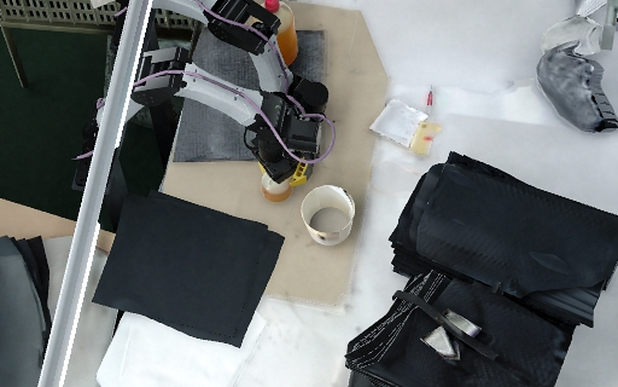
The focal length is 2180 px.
- Depth of the surface at [94, 21] from the viewer?
- 17.5 feet
- Please estimate how far the small cream cup at [328, 229] lies from the grey plastic bag at [569, 47].
- 2.1 feet
- What's the 3D distance the black fabric panel at [192, 289] to the surface at [94, 21]?
- 3.3 feet
- Looking at this photo, what's the depth of the surface at [576, 40]?
- 15.4 feet
- What's the camera's distance to the white sheet at [151, 347]?
- 14.9 feet
- Depth estimate for the grey plastic bag at [569, 47], please.
- 15.4 feet
- Camera distance of the surface at [139, 230]?
- 15.3 feet
